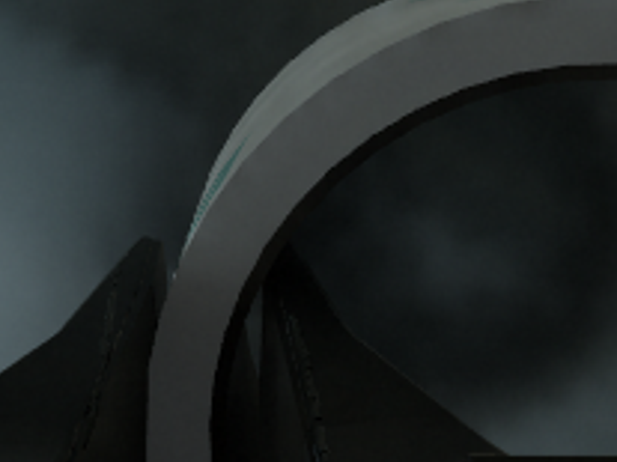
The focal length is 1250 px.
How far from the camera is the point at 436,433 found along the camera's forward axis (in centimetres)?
9.0

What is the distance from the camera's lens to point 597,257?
8.40 inches

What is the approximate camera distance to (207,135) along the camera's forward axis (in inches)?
8.12

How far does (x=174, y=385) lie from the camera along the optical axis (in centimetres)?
13.1

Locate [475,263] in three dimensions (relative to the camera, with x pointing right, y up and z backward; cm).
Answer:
(2.8, -0.6, -21.3)

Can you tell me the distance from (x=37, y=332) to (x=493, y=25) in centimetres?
11.6

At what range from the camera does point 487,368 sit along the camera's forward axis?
0.711 feet

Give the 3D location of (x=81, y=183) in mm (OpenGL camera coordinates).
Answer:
(-38, 8, -207)

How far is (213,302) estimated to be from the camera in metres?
0.13

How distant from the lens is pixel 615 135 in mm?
209

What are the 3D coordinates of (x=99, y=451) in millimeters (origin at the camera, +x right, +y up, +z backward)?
(-17, -17, -99)

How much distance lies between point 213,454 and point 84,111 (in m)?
0.09

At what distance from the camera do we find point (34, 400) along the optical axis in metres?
0.10

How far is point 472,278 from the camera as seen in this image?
213 millimetres
